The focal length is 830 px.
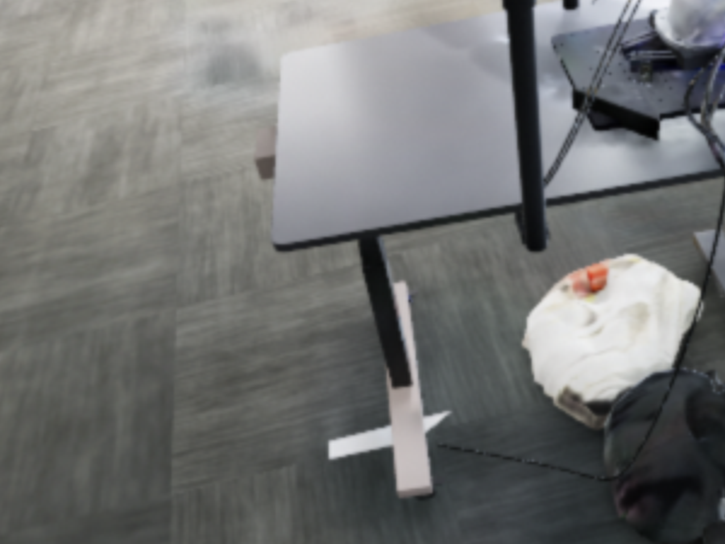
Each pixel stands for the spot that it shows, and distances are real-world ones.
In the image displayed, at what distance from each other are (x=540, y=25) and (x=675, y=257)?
0.847 metres

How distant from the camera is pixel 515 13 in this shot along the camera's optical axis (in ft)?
3.081

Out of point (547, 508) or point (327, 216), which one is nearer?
point (327, 216)

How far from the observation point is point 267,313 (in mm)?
2268

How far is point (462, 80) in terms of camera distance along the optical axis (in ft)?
4.856

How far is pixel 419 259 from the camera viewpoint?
2.308 metres

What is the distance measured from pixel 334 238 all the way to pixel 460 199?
19.6 cm

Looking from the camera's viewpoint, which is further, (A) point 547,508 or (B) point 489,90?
(A) point 547,508

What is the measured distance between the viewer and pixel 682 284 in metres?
1.953

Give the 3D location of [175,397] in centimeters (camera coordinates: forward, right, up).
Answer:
(211.0, -46.9, -31.4)

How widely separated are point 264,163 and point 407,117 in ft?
0.859

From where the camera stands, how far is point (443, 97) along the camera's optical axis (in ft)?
4.762

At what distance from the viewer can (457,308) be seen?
214.9 centimetres

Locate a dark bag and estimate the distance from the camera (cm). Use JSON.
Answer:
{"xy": [711, 446], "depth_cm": 162.1}

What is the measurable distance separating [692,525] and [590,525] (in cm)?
18.8

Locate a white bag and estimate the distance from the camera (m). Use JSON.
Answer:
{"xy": [648, 308], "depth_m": 1.905}

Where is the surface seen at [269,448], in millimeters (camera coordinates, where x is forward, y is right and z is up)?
(1943, -214, -405)

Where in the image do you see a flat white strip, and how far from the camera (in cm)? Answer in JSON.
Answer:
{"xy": [351, 443], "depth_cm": 190.7}

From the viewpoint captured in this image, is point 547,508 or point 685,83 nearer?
point 685,83

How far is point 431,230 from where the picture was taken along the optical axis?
2.386 meters
